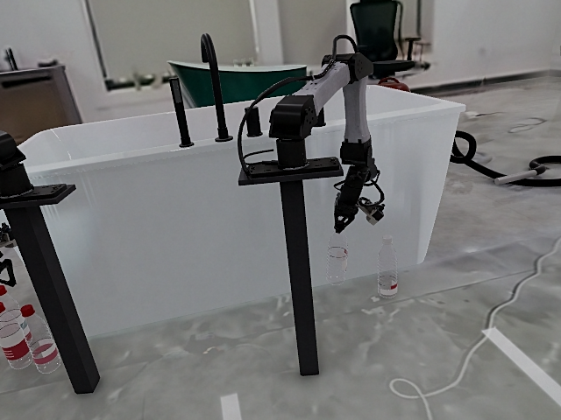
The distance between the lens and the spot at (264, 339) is 4.3 ft.
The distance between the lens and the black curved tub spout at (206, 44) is 3.9 ft.
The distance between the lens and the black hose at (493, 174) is 7.5 ft.
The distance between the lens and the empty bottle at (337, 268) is 4.4 ft.
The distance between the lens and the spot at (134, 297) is 4.5 ft.
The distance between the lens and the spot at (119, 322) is 4.6 ft.
